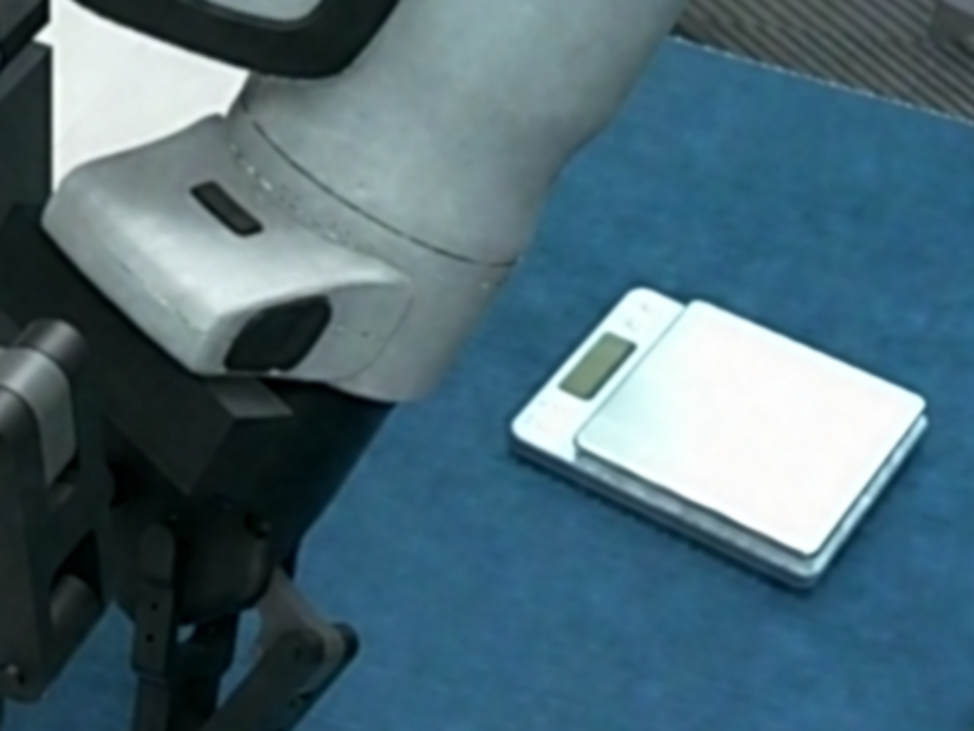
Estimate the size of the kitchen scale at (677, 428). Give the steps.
Physical span ≈ 12.3 cm
Edges: (573, 354), (873, 500)
Span in the image = √((873 - 573)² + (500 - 354)²) = 334 px
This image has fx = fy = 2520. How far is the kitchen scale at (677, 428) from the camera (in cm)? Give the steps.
Depth = focal length · physical span / span in the image = 2520 · 12.3 / 334 = 92.8 cm
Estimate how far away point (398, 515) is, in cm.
91.0
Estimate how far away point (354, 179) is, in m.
0.633
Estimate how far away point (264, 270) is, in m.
0.621
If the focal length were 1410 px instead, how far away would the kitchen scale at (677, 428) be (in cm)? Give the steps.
Depth = focal length · physical span / span in the image = 1410 · 12.3 / 334 = 51.9 cm
